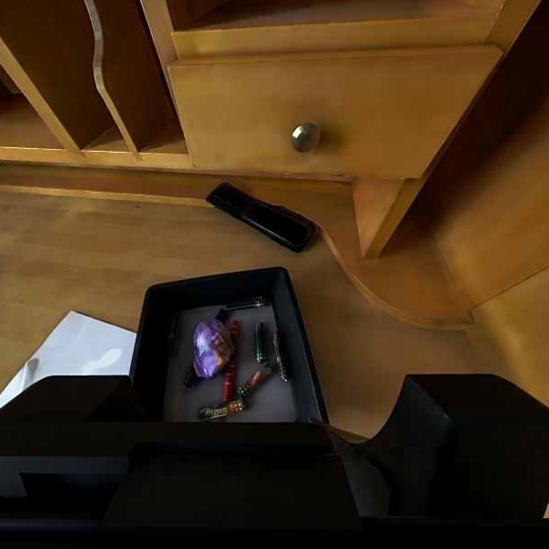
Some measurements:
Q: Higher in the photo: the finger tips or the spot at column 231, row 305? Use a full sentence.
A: The spot at column 231, row 305 is higher in the photo.
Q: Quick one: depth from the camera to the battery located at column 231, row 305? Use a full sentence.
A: The depth of the battery located at column 231, row 305 is 10.9 in.
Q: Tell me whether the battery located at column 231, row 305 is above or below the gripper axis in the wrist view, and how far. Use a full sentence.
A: In tool coordinates, the vertical delta from the gripper's pointing axis to the battery located at column 231, row 305 is 0.3 in up.
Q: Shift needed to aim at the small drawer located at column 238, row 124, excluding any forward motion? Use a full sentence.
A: Aiming the tool tip at the small drawer without moving forward requires 0.9 in to the left and 7.6 in up.
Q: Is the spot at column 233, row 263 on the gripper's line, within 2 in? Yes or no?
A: No.
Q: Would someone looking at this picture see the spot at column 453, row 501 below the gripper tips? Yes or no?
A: Yes.
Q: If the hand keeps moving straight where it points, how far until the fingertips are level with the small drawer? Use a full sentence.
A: The approach-axis offset between the TCP and the small drawer is 3.5 in.
